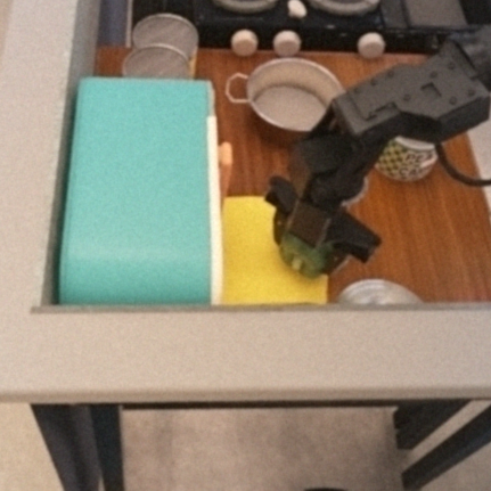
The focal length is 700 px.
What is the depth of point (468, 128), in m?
0.456
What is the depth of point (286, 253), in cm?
61.2
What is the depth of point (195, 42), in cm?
71.5
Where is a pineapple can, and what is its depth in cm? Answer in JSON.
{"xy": [191, 51], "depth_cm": 70.9}
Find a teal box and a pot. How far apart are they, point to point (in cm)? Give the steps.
Teal box: at (171, 231), depth ~ 47.9 cm
Pot: at (284, 112), depth ~ 73.7 cm
Gap across the image ~ 17.3 cm
Depth gap = 73.7 - 47.9 = 25.8 cm
Straight-line distance = sqrt(gap across the image**2 + depth gap**2) = sqrt(17.3**2 + 25.8**2) = 31.1 cm
